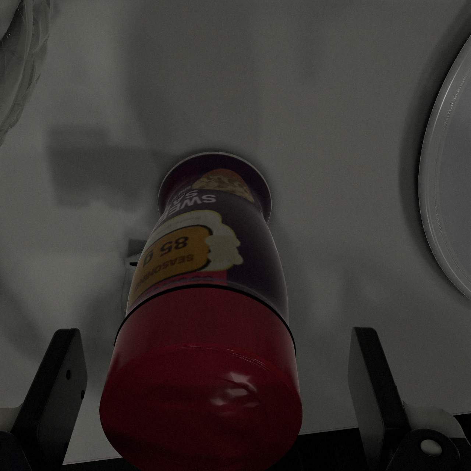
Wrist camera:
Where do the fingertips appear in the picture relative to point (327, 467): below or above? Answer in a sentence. In the picture, the fingertips are above point (327, 467).
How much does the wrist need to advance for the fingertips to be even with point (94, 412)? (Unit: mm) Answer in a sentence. Point (94, 412) is 82 millimeters ahead.
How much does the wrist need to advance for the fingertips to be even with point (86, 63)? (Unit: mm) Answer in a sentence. Point (86, 63) is 80 millimeters ahead.
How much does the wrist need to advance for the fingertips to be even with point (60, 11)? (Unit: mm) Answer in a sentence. Point (60, 11) is 80 millimeters ahead.
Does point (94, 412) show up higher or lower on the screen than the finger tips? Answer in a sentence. In the picture, point (94, 412) appears lower than the finger tips.
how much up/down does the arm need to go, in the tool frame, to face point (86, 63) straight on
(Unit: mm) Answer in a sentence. Move 65 millimeters up.
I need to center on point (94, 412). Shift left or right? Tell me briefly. Left.
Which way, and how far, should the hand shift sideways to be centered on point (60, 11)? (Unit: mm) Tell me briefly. Roughly 59 millimeters left for point (60, 11).
